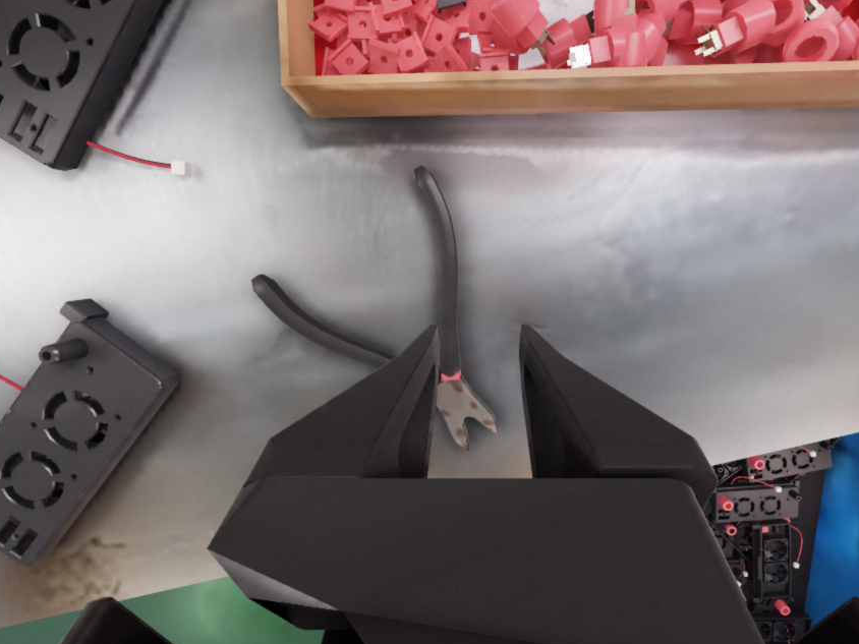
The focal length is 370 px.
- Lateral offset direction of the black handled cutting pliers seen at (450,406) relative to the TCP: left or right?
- Left.
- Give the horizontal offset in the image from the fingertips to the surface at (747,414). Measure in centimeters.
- Right 15.0 centimeters.
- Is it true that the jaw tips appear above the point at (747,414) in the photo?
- Yes.
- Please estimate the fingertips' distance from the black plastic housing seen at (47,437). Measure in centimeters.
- 24.2 centimeters.
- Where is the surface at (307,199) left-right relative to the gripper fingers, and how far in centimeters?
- Left 9.0 centimeters.
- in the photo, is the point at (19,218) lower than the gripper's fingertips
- No.
